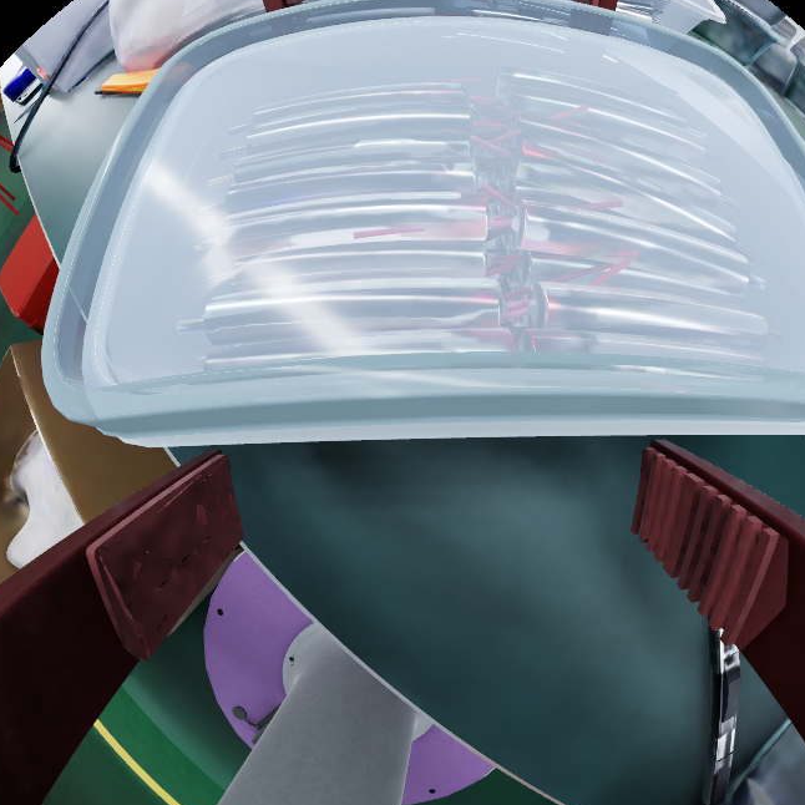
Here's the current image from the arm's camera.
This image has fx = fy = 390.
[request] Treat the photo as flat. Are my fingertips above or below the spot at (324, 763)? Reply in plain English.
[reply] The fingertips appear above the spot at (324, 763) in the photo.
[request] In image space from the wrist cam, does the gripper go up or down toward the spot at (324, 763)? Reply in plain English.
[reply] Should be down.
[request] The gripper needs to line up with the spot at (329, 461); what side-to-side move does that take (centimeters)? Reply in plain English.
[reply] I'd say 3.1 centimetres to the left.
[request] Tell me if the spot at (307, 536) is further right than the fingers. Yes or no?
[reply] No
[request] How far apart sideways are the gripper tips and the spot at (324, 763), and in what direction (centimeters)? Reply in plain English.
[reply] From here, 8.8 centimetres to the left.
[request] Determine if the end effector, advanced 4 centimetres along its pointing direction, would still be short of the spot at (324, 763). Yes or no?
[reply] Yes
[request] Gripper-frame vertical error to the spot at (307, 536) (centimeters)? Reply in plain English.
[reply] Shift 2.4 centimetres down to line up.
